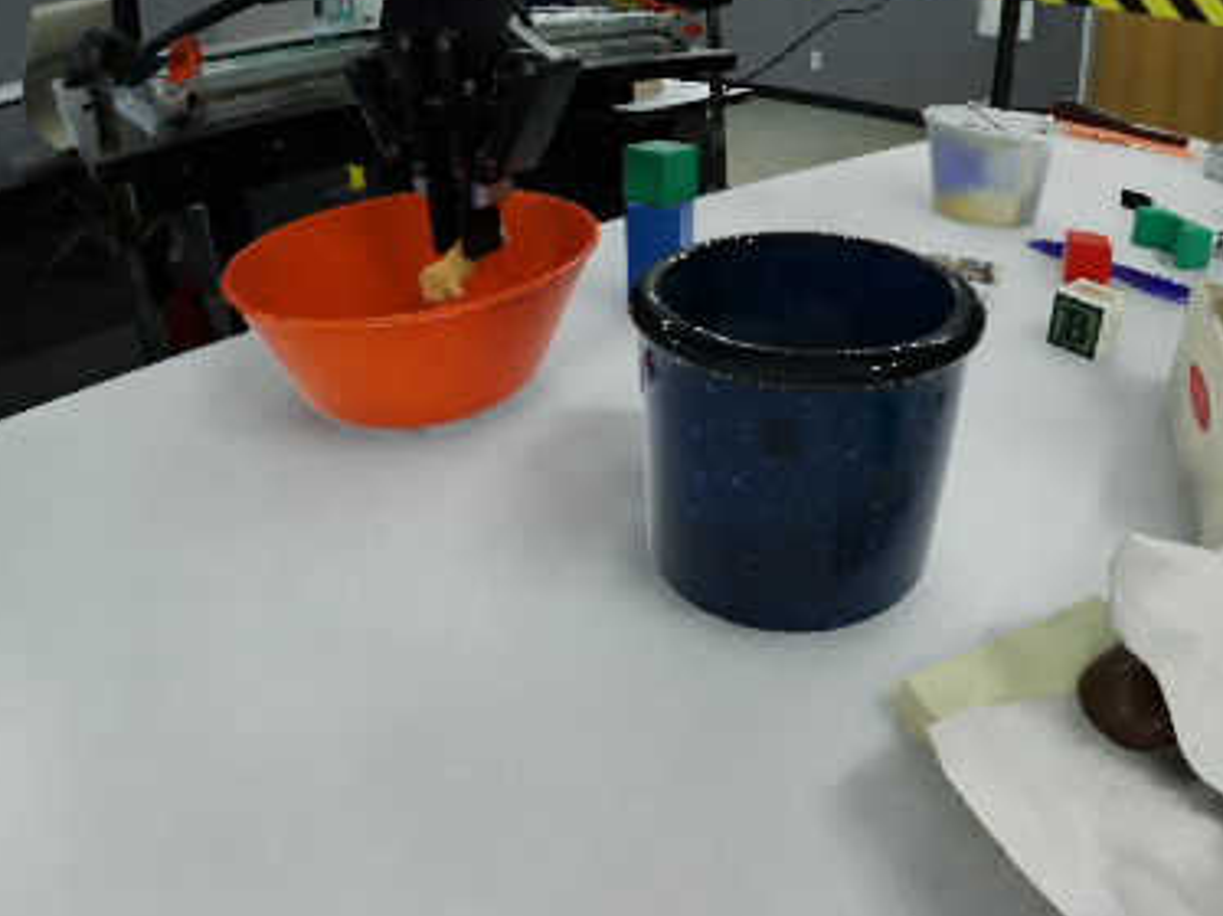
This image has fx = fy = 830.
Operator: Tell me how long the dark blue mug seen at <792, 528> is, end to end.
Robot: Around 13.0 cm long.
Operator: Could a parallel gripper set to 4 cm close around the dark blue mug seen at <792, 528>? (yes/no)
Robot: No.
